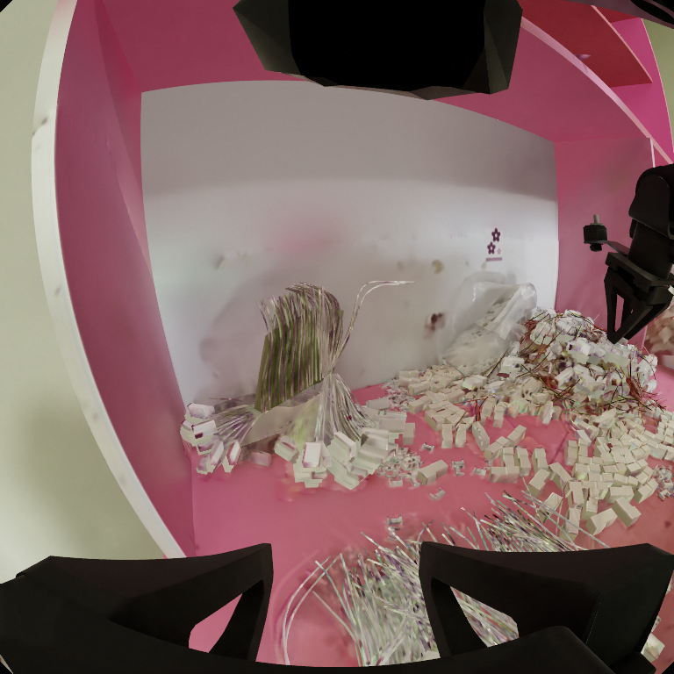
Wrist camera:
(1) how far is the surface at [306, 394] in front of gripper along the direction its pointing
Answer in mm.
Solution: Approximately 261mm.
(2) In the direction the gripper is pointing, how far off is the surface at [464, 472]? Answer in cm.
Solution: Looks like 15.5cm.
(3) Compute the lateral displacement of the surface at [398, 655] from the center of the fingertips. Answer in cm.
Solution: 2.7cm right, more or less.
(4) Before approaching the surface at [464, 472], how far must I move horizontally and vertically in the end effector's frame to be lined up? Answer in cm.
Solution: The gripper should go 10.4cm right and 1.9cm down.
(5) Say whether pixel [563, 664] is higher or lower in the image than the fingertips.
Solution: In the image, pixel [563, 664] appears lower than the fingertips.
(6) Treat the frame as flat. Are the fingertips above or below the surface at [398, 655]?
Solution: The fingertips appear above the surface at [398, 655] in the frame.
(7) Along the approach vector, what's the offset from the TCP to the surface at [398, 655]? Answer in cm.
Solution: Roughly 2.3cm.
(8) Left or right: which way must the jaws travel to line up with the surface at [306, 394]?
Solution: left
